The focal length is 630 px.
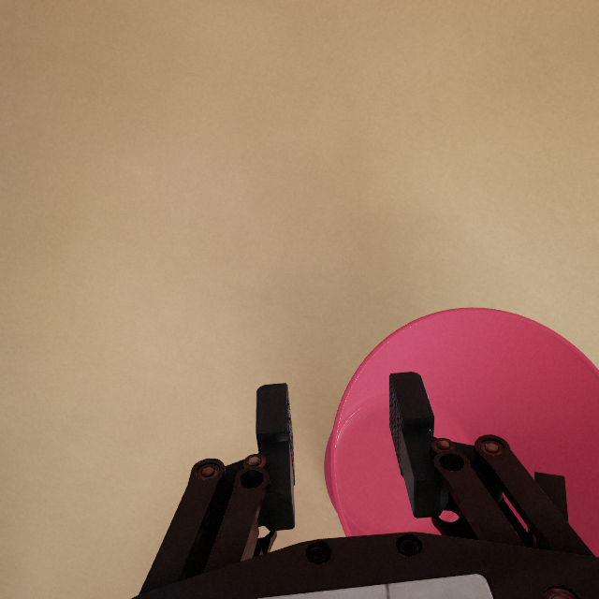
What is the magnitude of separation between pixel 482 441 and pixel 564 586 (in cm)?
3.9

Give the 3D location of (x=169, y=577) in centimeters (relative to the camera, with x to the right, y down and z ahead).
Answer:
(-2.3, 5.0, 11.5)

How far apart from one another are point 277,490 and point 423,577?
3.8cm

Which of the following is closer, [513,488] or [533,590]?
[533,590]

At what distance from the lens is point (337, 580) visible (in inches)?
4.23

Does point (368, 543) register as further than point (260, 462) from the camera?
No

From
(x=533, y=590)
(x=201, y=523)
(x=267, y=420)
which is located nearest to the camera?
(x=533, y=590)

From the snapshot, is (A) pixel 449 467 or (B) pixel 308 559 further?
(A) pixel 449 467

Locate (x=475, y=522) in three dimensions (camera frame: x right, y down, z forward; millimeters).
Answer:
(33, 42, 120)

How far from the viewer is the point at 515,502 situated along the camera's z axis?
12.4 centimetres

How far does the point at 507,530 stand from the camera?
0.386ft

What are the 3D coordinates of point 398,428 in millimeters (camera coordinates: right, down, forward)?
(24, 31, 153)

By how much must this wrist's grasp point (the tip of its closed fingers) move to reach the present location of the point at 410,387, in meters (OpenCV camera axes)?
(0.017, -0.008, -0.007)

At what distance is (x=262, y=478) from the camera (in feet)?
0.446

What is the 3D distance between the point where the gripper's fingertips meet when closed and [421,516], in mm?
34

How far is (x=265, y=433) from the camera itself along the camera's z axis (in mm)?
146

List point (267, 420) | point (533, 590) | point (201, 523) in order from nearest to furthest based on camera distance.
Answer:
point (533, 590) < point (201, 523) < point (267, 420)

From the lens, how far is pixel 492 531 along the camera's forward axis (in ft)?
0.387

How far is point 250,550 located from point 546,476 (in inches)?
2.46

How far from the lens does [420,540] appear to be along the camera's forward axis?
0.371ft

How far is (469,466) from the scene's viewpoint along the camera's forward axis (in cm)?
13.2

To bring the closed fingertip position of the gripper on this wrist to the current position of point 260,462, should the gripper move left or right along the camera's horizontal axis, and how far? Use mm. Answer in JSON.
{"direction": "left", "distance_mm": 19}

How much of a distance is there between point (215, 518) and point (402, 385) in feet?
0.179

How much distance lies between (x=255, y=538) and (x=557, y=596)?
0.056 m

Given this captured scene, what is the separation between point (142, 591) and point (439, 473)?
0.062 metres

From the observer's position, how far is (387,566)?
10.9cm
